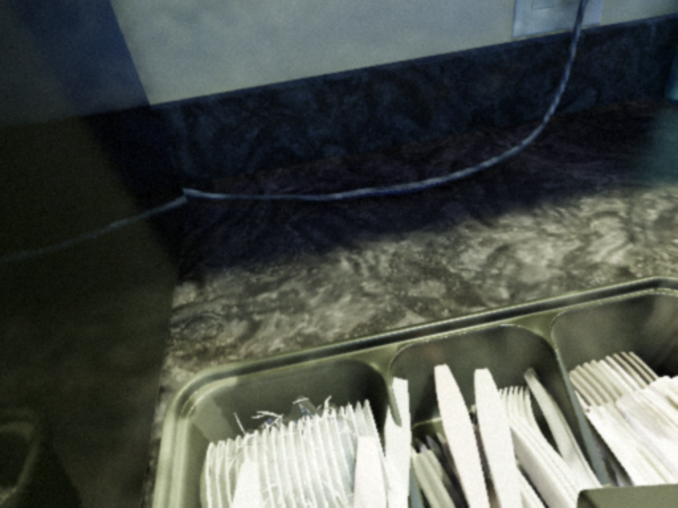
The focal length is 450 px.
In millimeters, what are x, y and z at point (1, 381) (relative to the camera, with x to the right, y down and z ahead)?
(-121, 46, 163)

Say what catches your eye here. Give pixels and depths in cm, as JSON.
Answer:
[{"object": "white fork", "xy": [368, 471], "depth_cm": 20.0}]

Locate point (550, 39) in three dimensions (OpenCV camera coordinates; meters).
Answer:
(0.250, -0.255, 0.537)

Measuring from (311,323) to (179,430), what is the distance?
0.149 meters

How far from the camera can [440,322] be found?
10.00 inches

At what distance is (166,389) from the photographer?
12.80 inches

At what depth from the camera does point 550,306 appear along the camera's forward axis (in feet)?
0.852

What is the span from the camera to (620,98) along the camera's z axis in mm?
603

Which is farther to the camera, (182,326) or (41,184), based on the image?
(182,326)

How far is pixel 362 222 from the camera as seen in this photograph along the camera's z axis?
0.457m

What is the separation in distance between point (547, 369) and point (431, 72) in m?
0.393

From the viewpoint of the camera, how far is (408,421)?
230 millimetres

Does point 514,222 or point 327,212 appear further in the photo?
point 327,212

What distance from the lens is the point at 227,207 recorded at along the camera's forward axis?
19.94 inches

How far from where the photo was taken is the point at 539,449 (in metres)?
0.219

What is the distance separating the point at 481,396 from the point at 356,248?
0.212m

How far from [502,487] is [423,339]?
3.23 inches

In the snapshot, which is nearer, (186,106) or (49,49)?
(49,49)
